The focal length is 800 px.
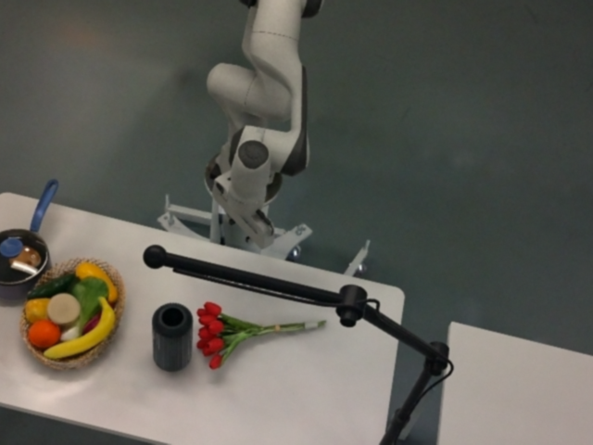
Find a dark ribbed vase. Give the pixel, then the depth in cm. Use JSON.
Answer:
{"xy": [175, 336], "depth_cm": 188.8}

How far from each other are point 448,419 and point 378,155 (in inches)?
68.43

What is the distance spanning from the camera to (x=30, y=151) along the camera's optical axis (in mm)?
3348

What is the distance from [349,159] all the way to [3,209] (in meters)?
1.69

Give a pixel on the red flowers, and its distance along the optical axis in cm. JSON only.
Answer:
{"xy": [208, 332], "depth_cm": 201.2}

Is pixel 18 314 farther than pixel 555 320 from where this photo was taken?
No

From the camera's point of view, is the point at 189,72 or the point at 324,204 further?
the point at 189,72

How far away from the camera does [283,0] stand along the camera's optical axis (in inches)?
70.99

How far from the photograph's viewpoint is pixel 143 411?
196.0 cm

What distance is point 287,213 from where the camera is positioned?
10.905ft

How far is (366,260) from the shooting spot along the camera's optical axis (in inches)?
127.31

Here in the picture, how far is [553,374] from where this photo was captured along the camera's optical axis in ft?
7.10

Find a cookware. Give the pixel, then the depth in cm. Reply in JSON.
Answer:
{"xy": [8, 256], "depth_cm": 202.3}

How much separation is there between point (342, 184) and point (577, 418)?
162.0 centimetres

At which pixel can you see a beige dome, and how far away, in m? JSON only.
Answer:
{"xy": [70, 308], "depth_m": 1.999}

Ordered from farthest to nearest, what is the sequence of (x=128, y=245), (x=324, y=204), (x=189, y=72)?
(x=189, y=72) → (x=324, y=204) → (x=128, y=245)

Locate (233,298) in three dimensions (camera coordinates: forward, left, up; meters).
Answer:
(2.182, 0.171, -0.207)

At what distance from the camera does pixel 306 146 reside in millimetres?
1846

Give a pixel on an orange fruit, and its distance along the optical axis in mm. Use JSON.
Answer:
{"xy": [42, 335], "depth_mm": 1958}

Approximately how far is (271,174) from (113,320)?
0.69 meters

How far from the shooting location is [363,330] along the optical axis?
2.17 meters

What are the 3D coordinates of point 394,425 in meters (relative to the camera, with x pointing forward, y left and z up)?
(1.680, -0.207, -0.428)

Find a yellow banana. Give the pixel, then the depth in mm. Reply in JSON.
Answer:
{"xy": [80, 344], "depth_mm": 1969}
